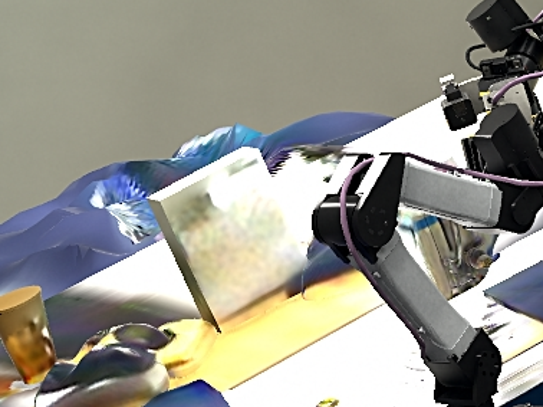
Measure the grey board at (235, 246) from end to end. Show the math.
True size ≈ 24.3 cm
Edges: (200, 169), (265, 310)
Size in the image = √((265 − 200)² + (310 − 169)²) = 155 px
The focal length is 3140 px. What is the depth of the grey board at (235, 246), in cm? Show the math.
Distance from the camera = focal length × true size ÷ size in the image = 3140 × 24.3 ÷ 155 = 492.3 cm
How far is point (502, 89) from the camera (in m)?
4.100
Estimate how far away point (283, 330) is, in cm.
479.5
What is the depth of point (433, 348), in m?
3.992
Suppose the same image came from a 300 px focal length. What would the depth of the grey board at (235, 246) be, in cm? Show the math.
Distance from the camera = focal length × true size ÷ size in the image = 300 × 24.3 ÷ 155 = 47.0 cm
